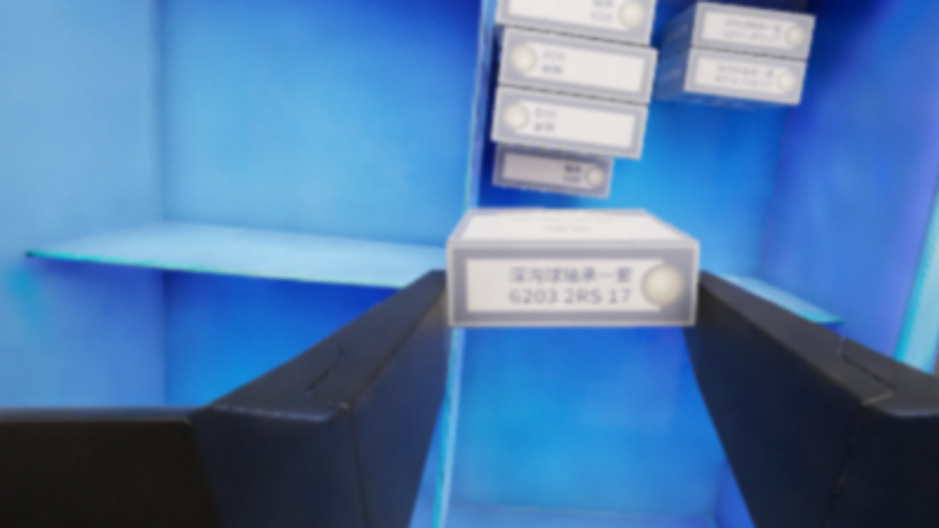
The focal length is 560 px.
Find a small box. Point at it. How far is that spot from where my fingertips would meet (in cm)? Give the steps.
Where the fingertips would meet: at (558, 297), depth ≈ 11.1 cm
Small box: at (484, 278), depth ≈ 9.9 cm
Ahead = object depth - fingertip depth = 9.9 - 11.1 = -1.2 cm
Right of the fingertips ≈ -1.3 cm
Down from the fingertips ≈ -0.4 cm
Straight-line distance = √(ahead² + right² + down²) = √((-1.2)² + (-1.3)² + (-0.4)²) = 1.8 cm
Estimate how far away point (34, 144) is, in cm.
18.4
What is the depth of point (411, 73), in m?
0.248
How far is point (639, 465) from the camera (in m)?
0.289
